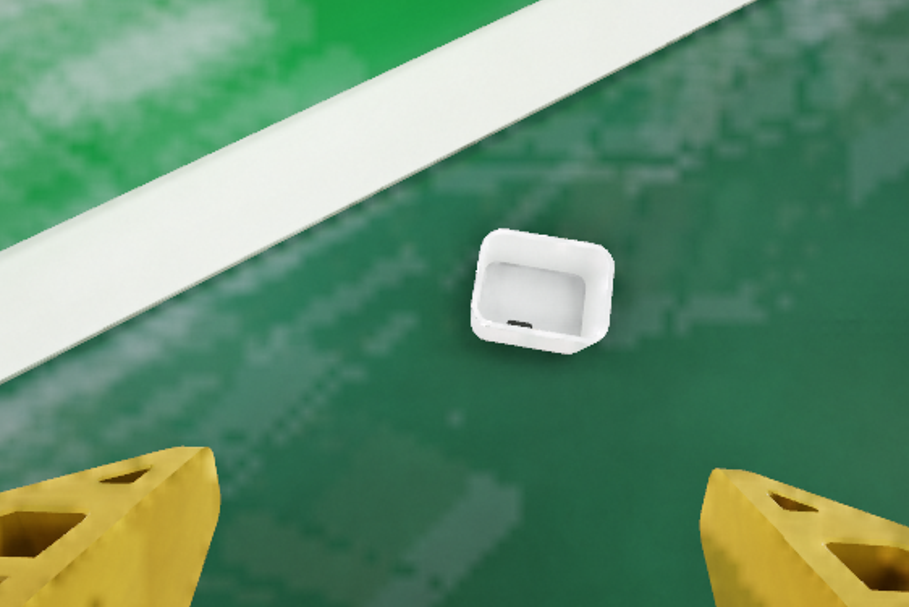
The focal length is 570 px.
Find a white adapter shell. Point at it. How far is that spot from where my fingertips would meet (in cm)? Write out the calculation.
Where the fingertips would meet: at (461, 477), depth ≈ 9.1 cm
White adapter shell: at (529, 297), depth ≈ 19.0 cm
Ahead = object depth − fingertip depth = 19.0 − 9.1 = 9.9 cm
Right of the fingertips ≈ 2.1 cm
Down from the fingertips ≈ -1.7 cm
Straight-line distance = √(ahead² + right² + down²) = √(9.9² + 2.1² + (-1.7)²) = 10.3 cm
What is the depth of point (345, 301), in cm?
19.0
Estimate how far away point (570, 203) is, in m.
0.20
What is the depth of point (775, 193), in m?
0.21
